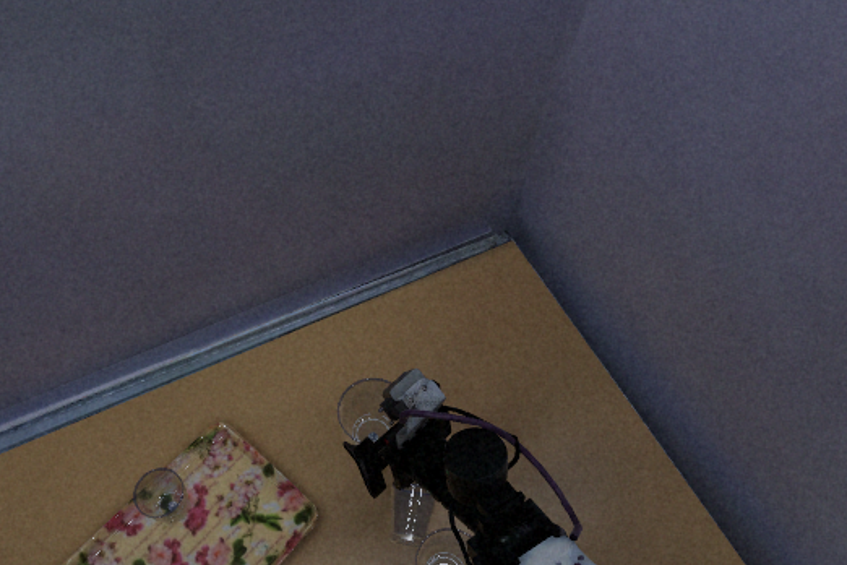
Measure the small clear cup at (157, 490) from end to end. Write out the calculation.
True span ≈ 7.3 cm
Edges: (151, 470), (169, 524)
Span in pixels = √((169 - 151)² + (524 - 470)²) = 57 px
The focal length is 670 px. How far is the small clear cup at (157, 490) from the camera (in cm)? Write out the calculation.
Distance from the camera = focal length × true span / span in pixels = 670 × 7.3 / 57 = 85.8 cm
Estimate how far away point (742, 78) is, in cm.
65.4
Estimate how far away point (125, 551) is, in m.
0.884
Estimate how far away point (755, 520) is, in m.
0.867
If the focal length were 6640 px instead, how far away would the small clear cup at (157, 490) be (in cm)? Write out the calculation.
Distance from the camera = focal length × true span / span in pixels = 6640 × 7.3 / 57 = 850.4 cm
